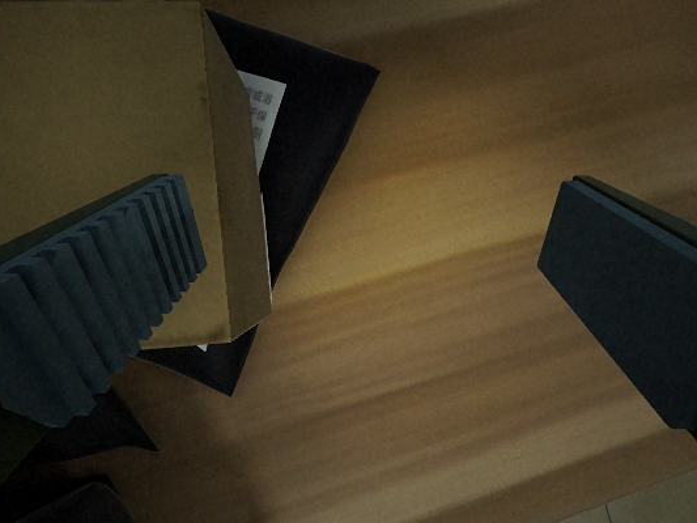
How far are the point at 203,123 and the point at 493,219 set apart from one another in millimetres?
206

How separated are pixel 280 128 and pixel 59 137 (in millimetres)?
102

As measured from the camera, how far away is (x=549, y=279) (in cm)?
7.9

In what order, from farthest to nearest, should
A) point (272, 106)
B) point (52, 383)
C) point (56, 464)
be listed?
point (56, 464) > point (272, 106) > point (52, 383)

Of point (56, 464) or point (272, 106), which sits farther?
point (56, 464)

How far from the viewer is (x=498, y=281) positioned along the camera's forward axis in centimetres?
25.2

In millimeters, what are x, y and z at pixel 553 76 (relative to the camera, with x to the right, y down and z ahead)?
(159, -143, 256)

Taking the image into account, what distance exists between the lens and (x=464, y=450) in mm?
250

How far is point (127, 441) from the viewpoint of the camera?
0.216 metres

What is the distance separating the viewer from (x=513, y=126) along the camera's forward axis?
254mm

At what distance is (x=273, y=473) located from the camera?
0.243m

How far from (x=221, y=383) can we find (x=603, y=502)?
0.300m

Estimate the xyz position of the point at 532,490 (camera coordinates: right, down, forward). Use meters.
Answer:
(0.141, 0.174, 0.252)

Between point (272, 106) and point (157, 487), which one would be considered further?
point (157, 487)

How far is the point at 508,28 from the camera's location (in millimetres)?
254

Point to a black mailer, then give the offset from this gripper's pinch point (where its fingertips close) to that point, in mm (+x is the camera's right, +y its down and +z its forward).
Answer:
(311,140), offset (-26, -63, 121)

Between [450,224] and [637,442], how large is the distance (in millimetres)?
227

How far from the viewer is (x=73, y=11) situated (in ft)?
0.420
